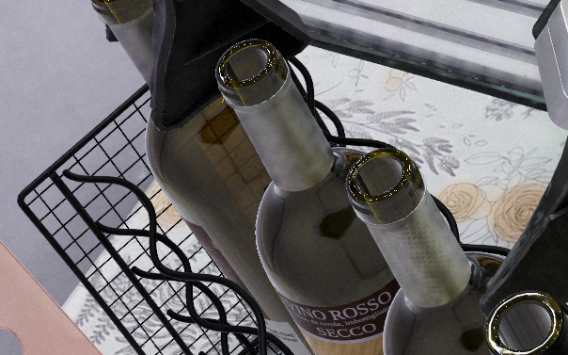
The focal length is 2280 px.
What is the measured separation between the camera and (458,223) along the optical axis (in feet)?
4.039

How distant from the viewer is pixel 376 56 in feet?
4.412

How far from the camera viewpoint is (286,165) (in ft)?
3.143

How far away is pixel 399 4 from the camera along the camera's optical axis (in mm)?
1348

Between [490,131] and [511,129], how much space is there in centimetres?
1.2

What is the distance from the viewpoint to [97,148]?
135.2 cm

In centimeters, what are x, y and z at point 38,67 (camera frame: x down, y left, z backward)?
(-6.3, 14.0, -129.7)

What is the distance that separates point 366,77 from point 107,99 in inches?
6.09

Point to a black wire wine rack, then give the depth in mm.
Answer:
(98, 227), 1115 mm

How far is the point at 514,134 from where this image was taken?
1.254 m

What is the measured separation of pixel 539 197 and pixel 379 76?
5.75 inches

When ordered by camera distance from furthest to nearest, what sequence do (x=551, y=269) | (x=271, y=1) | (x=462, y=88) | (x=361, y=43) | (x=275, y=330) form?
(x=361, y=43) → (x=462, y=88) → (x=275, y=330) → (x=271, y=1) → (x=551, y=269)

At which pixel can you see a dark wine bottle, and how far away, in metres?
[531,320], 0.816 metres

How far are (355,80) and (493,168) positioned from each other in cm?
12.0

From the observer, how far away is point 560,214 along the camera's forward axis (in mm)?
829

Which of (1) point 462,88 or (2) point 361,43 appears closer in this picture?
(1) point 462,88

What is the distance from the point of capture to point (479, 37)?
1.310m

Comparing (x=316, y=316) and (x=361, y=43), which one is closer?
(x=316, y=316)

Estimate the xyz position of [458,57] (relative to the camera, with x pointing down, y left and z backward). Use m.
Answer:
(-0.068, -0.100, -1.304)
